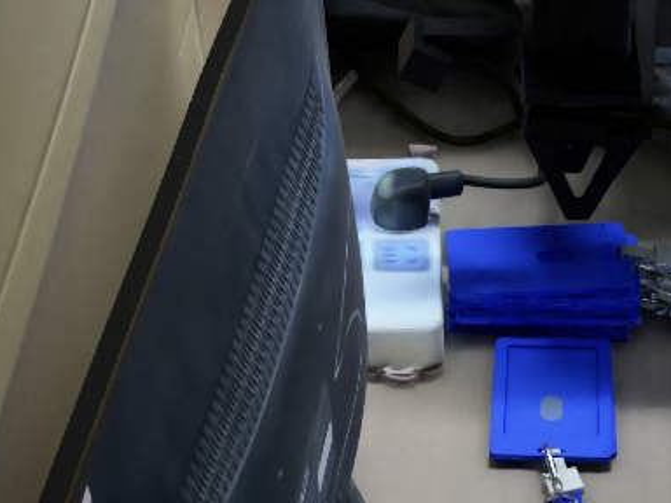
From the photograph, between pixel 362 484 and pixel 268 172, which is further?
pixel 362 484

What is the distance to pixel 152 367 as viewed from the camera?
0.896 m

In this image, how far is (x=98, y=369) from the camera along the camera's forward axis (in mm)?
851

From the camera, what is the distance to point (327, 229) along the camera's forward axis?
3.656ft

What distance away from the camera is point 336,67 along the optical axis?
68.25 inches

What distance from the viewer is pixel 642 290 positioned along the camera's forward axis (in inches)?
57.83

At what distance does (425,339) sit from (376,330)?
0.029 m

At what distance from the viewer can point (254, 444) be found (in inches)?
38.48

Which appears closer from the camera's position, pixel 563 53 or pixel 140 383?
pixel 140 383

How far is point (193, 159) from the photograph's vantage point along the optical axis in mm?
958

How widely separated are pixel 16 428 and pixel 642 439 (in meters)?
0.599

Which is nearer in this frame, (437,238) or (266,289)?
(266,289)

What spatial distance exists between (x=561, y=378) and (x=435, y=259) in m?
0.115

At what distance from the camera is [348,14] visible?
5.486ft

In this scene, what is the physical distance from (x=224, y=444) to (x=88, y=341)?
72 millimetres

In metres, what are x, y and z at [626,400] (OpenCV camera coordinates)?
(0.170, 0.087, 1.407)

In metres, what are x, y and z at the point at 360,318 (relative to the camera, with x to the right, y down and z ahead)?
(0.012, 0.033, 1.185)

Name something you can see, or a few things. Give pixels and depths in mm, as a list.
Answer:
- blue card holders (551, 269): 1453 mm
- dark grey cable (535, 180): 1511 mm
